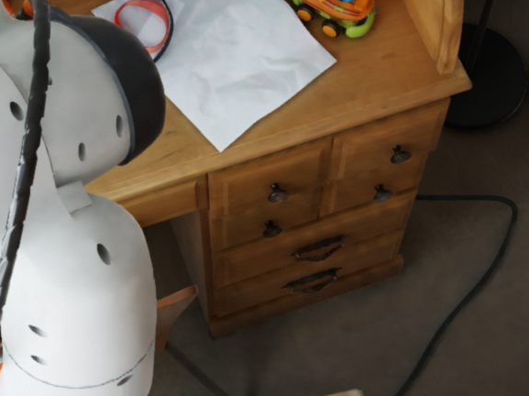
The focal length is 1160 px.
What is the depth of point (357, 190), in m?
1.773
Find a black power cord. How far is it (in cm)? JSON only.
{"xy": [169, 37], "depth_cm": 154.7}
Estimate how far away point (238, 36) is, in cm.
158.2
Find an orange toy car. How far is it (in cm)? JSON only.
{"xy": [347, 5], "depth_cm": 155.5}
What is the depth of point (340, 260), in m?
2.025
